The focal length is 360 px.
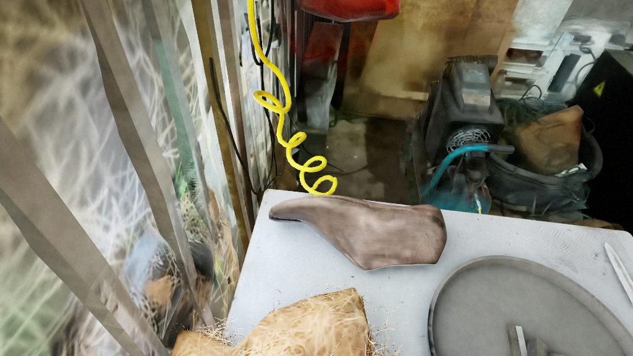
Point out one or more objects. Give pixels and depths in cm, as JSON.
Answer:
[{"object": "hanging black cable", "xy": [226, 120], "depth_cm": 66.2}, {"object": "air compressor", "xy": [450, 114], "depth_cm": 111.9}, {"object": "yellow coiled air hose", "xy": [253, 30], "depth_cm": 38.1}]

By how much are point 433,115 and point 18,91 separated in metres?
1.234

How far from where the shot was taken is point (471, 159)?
1098mm

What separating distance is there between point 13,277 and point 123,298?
98mm

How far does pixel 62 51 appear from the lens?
23.1 centimetres

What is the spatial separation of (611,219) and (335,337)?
147.4 cm

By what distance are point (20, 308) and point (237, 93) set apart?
1.993 feet

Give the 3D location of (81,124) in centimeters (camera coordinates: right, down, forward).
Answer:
(-17.2, -3.9, 26.1)

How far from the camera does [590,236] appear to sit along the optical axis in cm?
53.5

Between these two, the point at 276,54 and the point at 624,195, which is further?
the point at 624,195

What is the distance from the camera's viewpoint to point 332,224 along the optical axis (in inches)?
18.31

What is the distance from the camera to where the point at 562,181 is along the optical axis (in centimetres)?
128.2

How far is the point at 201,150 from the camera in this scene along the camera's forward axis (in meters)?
0.599

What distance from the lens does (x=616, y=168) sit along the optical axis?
1.336m

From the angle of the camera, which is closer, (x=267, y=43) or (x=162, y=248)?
(x=162, y=248)

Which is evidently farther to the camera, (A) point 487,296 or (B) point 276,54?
(B) point 276,54

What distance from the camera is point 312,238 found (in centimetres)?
51.0

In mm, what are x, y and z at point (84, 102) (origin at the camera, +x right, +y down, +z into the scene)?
(-171, -56, 263)
